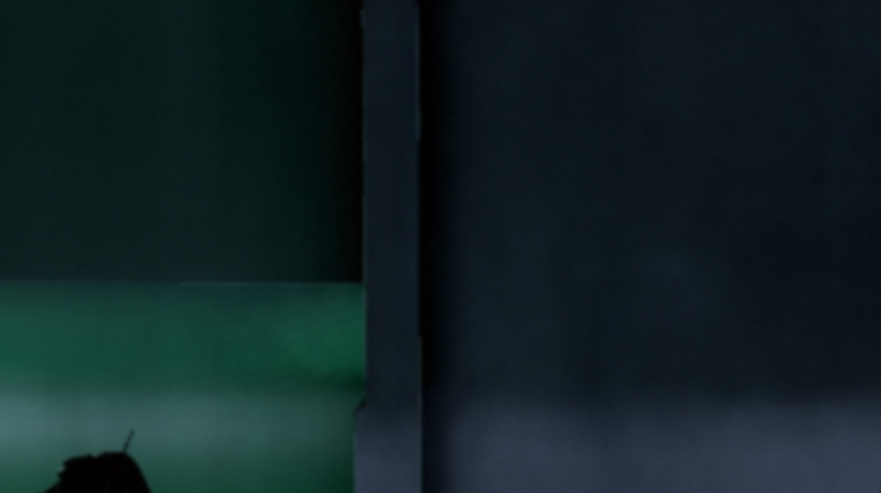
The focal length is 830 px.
**The spot at (260, 170) left of the gripper? True or false?**
true

**gripper pushed 59 millimetres where it points... still short of the spot at (260, 170)? True or false?**
true

**tool tip to the spot at (870, 42), distance please
Spell it out.**
one hundred thirty-eight millimetres

